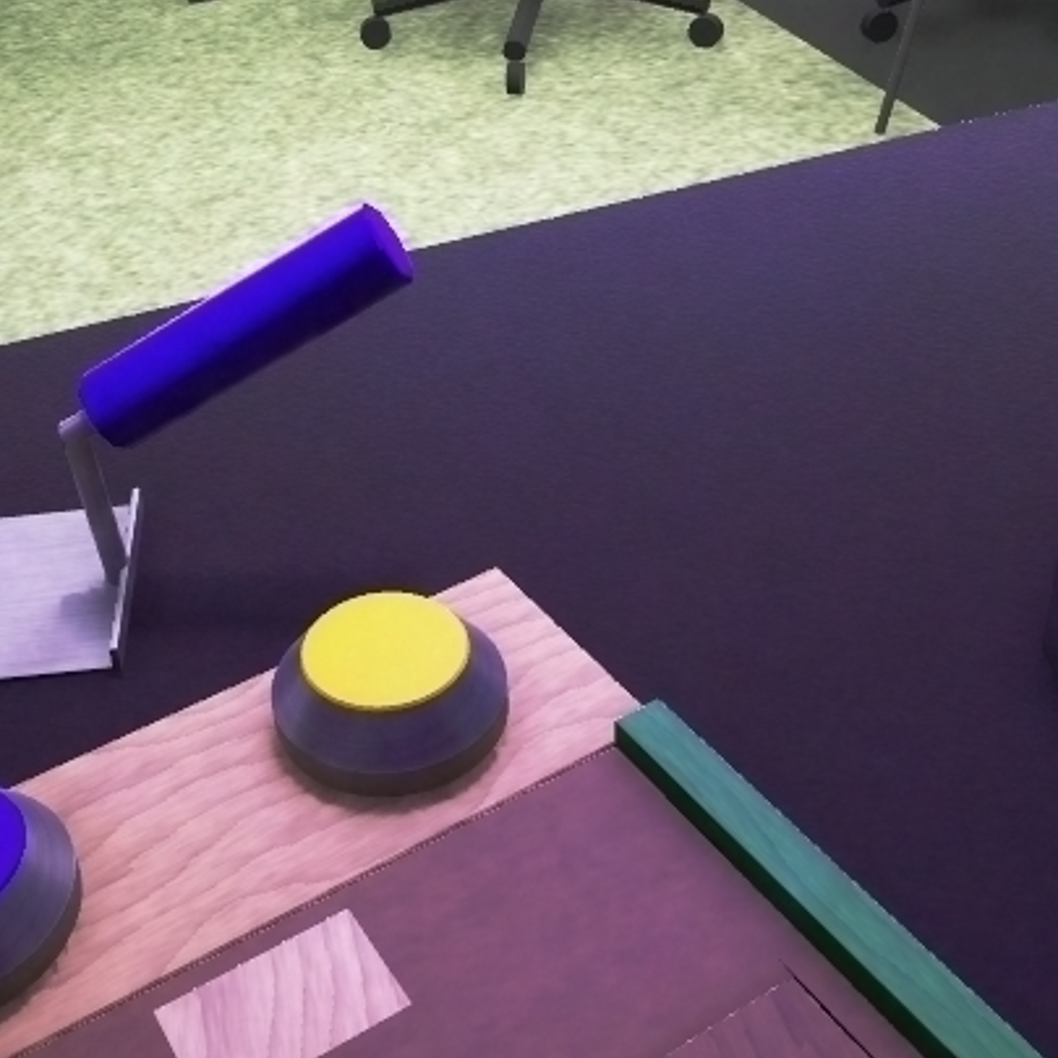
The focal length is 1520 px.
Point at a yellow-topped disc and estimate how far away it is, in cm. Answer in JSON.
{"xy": [398, 657], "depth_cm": 27.5}
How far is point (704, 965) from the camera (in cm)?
23.3
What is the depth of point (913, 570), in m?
0.354
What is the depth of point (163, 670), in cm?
35.1
